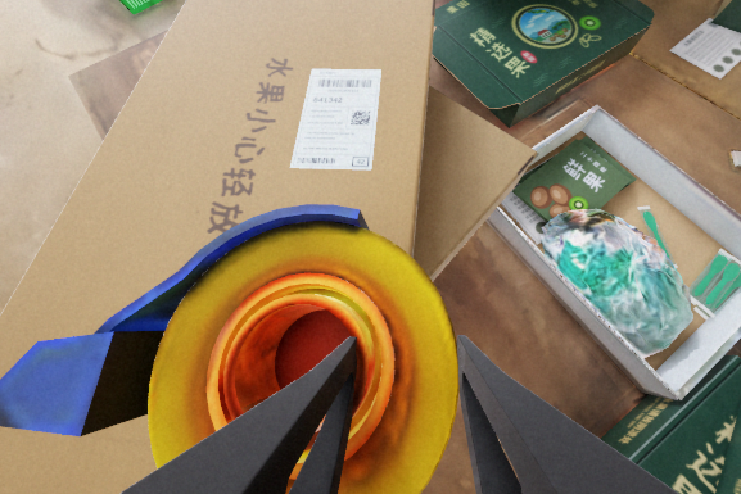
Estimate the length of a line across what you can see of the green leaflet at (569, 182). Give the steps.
Real size ≈ 13.3 cm
Opposite edges: (551, 160), (590, 209)
Size in the image = √((590 - 551)² + (209 - 160)²) = 63 px
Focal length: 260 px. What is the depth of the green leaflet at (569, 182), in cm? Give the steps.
Distance = focal length · real size / size in the image = 260 · 13.3 / 63 = 54.9 cm
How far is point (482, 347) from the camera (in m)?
0.470
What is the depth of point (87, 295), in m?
0.205
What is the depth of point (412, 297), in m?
0.115
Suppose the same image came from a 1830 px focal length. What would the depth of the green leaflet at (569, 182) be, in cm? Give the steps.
Distance = focal length · real size / size in the image = 1830 · 13.3 / 63 = 386.3 cm
